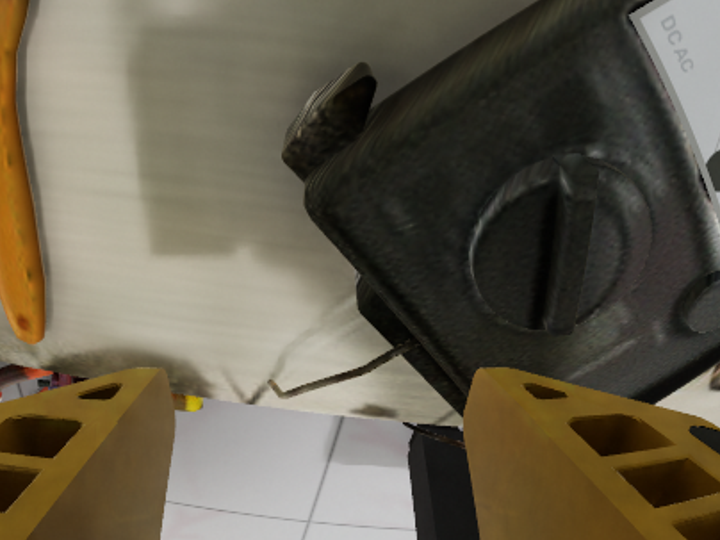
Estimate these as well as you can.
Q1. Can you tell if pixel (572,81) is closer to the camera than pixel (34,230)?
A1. Yes

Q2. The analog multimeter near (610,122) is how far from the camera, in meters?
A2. 0.104 metres

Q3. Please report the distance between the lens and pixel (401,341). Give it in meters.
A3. 0.142 metres

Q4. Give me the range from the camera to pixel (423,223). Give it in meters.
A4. 0.115 metres

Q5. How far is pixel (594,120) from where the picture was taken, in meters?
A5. 0.103 metres

